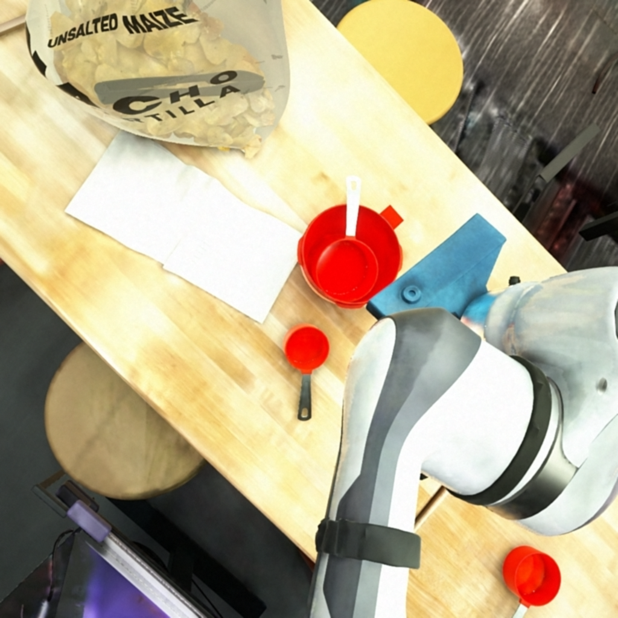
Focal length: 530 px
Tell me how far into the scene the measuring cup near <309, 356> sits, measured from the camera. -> Roughly 76.0 cm from the viewpoint.
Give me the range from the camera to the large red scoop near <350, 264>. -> Roughly 77.2 cm from the viewpoint.
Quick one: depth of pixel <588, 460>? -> The depth is 30.5 cm.
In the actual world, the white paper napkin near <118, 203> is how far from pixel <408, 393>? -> My estimate is 58.3 cm.
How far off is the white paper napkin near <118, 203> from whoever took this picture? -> Approximately 73.9 cm.
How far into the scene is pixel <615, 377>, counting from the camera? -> Approximately 29.1 cm.
